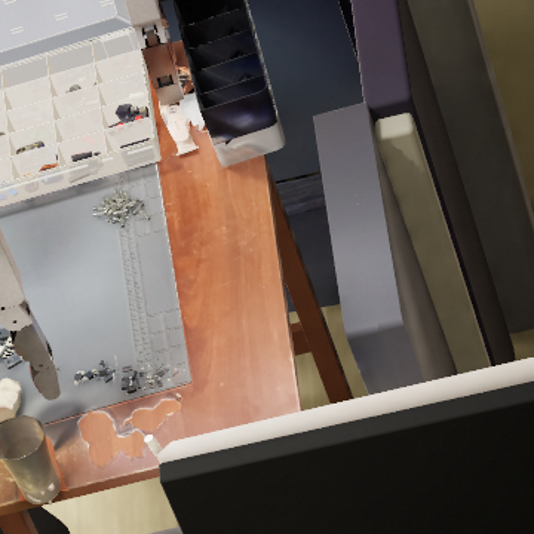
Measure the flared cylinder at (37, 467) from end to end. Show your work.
Actual span ≈ 11.2 cm
Edges: (6, 421), (57, 495)
Span in the image = sqrt((57 - 6)^2 + (495 - 421)^2) = 90 px
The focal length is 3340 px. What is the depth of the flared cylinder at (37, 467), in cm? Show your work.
Depth = focal length * actual span / span in the image = 3340 * 11.2 / 90 = 415.6 cm
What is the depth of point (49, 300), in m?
4.286
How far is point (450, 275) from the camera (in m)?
4.388
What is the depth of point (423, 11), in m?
4.536
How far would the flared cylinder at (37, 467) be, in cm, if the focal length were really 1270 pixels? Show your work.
Depth = focal length * actual span / span in the image = 1270 * 11.2 / 90 = 158.0 cm
